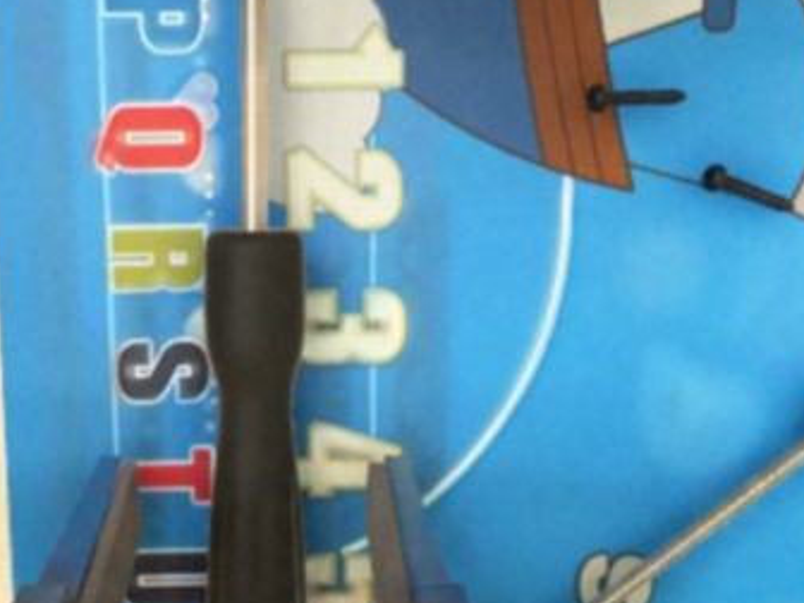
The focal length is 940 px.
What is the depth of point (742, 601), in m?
0.193
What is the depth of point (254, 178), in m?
0.170
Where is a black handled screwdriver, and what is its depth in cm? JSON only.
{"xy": [254, 329], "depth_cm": 16.6}
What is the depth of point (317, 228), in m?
0.183
